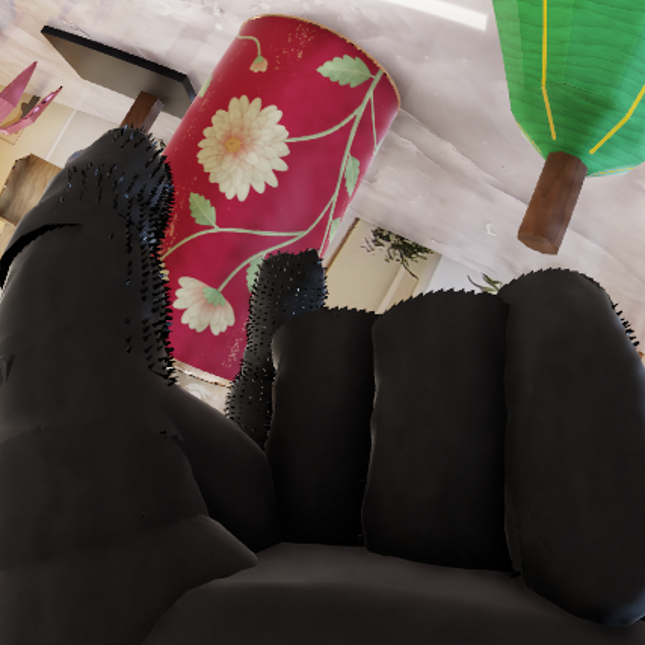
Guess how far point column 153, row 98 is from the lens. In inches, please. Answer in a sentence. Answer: Point column 153, row 98 has a depth from the camera of 15.9 inches.
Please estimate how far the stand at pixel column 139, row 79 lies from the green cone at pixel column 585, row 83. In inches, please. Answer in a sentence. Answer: The stand at pixel column 139, row 79 and the green cone at pixel column 585, row 83 sit about 15.0 inches from each other.
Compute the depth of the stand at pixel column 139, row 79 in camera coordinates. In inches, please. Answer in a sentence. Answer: The stand at pixel column 139, row 79 appears at a camera distance of 14.7 inches.
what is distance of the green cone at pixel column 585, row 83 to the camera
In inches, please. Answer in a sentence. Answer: Along the camera's viewing axis, the green cone at pixel column 585, row 83 is 4.1 inches out.
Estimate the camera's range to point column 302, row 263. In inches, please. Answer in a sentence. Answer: Looking through the camera, point column 302, row 263 is about 5.2 inches away.
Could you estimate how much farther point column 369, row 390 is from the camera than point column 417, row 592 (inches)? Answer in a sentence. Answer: Seen from the camera, point column 369, row 390 lies further off than point column 417, row 592 by about 1.1 inches.
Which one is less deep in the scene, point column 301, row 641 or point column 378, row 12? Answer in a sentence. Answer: Point column 301, row 641 and point column 378, row 12 differ in depth, and the closer of them is point column 301, row 641.
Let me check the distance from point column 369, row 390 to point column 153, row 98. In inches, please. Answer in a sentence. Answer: A straight line from point column 369, row 390 to point column 153, row 98 would be 17.0 inches long.
